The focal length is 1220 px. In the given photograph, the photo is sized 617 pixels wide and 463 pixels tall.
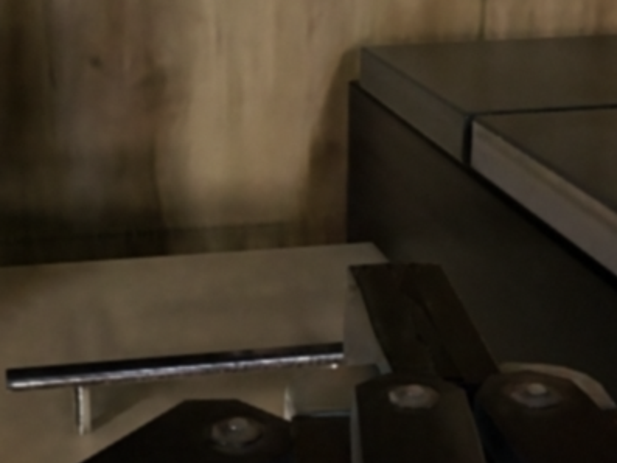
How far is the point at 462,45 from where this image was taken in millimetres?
909

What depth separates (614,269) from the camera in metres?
0.547

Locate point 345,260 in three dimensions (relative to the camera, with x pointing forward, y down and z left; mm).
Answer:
(860, 20, -25)

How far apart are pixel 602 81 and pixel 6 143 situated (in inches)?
16.95

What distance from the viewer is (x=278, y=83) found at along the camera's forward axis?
3.092 ft

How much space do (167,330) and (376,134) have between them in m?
0.239

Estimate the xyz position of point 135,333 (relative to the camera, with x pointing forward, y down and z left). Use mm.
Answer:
(735, 61, 105)

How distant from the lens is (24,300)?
30.65 inches

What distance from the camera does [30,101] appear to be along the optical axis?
35.45 inches

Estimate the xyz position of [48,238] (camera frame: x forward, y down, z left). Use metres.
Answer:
(0.938, 0.006, 0.203)

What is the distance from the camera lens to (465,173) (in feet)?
2.355

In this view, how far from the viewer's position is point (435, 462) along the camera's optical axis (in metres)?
0.112

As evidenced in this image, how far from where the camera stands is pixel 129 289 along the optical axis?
2.624 feet

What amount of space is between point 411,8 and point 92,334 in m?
0.382

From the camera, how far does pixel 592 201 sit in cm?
56.1
